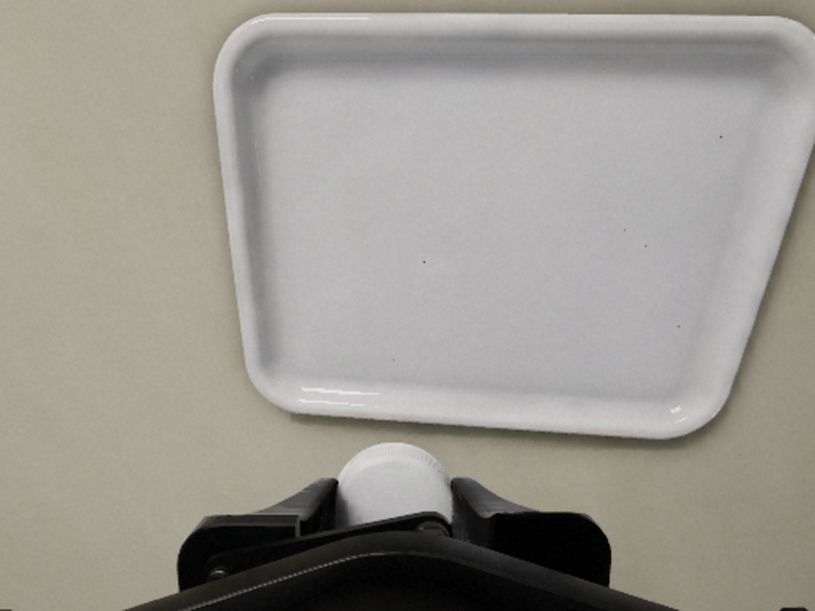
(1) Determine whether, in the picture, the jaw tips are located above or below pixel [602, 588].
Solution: The jaw tips appear above pixel [602, 588] in the picture.
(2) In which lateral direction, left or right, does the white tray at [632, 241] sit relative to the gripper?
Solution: For the white tray at [632, 241], it's right.
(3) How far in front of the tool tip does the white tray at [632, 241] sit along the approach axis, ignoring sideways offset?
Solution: About 10.0 cm, forward only.
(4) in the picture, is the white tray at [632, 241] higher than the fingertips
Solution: Yes.
